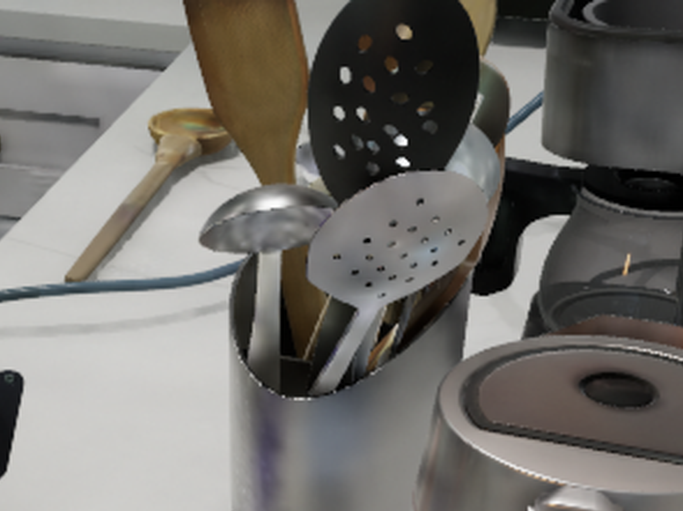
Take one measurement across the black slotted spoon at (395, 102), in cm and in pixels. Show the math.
Physical size: about 6.8 cm
Opposite edges: (308, 102), (476, 102)
Size in pixels = 476 - 308 = 168 px
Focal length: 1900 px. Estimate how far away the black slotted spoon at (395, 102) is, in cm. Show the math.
Distance from the camera = focal length * physical size / size in pixels = 1900 * 6.8 / 168 = 76.9 cm
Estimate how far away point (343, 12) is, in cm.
74.9
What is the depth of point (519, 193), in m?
1.165
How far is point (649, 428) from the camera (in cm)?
64.3
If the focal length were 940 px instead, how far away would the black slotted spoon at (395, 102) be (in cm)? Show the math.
Distance from the camera = focal length * physical size / size in pixels = 940 * 6.8 / 168 = 38.0 cm
